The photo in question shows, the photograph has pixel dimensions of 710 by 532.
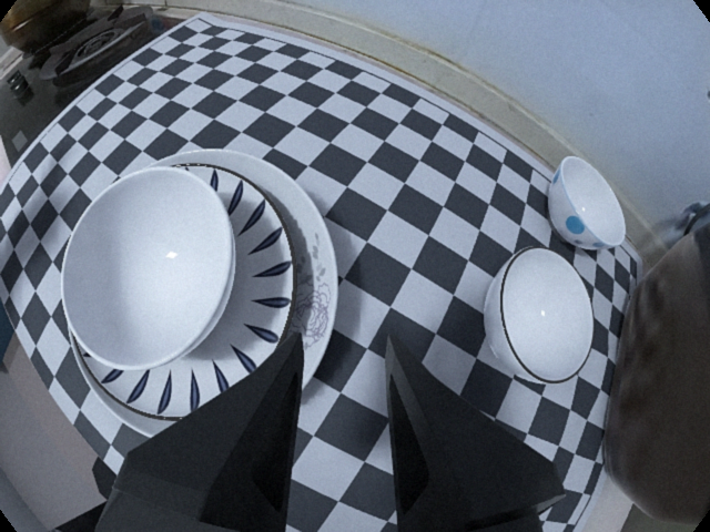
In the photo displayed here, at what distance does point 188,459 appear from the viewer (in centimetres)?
3.7

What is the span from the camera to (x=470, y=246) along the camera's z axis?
27.1cm

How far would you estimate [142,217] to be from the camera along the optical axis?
16.4 centimetres

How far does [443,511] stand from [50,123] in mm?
586

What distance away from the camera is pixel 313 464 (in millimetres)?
185

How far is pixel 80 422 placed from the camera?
15.3 cm

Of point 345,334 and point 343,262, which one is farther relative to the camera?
point 343,262

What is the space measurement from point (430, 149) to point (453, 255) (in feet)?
0.426

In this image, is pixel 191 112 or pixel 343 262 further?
pixel 191 112

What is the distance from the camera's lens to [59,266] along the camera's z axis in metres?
0.195

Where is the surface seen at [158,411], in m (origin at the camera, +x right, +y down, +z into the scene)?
(-0.122, 0.090, 0.139)

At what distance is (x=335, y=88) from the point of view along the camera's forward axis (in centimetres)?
32.4

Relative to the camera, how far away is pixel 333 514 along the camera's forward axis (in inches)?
6.70

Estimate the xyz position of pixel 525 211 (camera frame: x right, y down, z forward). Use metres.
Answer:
(0.198, -0.064, 0.302)

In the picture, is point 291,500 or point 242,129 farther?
point 242,129

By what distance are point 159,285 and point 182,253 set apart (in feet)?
0.092

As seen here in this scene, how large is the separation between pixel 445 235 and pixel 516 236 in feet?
0.294
